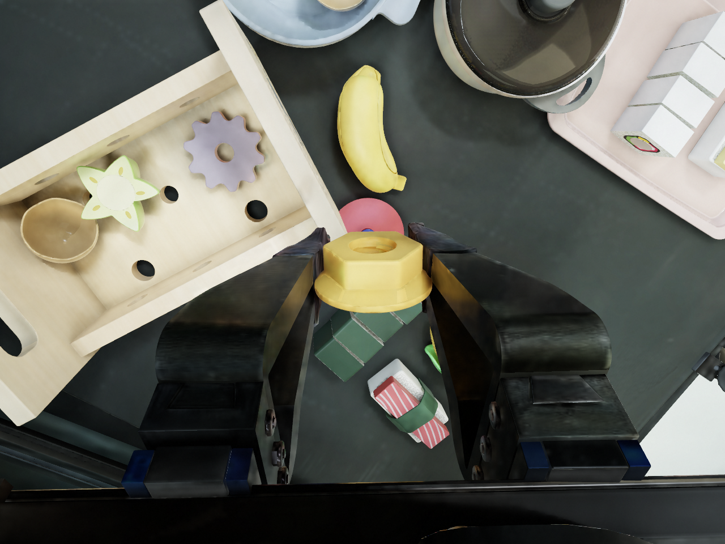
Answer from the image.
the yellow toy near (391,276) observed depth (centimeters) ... 11.6
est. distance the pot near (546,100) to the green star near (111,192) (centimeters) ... 29.3
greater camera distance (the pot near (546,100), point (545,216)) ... point (545,216)
